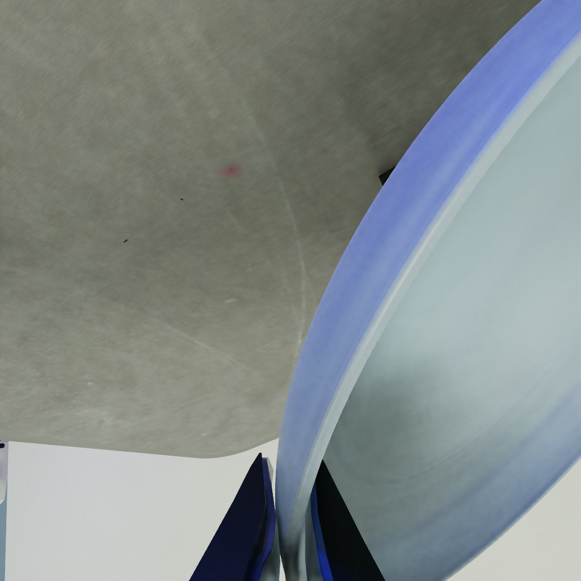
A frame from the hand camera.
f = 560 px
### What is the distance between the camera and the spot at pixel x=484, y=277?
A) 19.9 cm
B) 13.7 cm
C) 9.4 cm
B

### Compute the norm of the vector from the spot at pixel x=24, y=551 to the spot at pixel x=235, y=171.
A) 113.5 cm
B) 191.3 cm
A

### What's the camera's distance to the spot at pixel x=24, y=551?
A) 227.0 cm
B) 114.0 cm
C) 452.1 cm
B

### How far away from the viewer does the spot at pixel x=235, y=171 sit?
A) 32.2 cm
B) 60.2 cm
A

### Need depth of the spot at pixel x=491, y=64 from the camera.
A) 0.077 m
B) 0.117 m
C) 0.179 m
A

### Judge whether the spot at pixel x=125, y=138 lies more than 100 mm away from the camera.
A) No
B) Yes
B

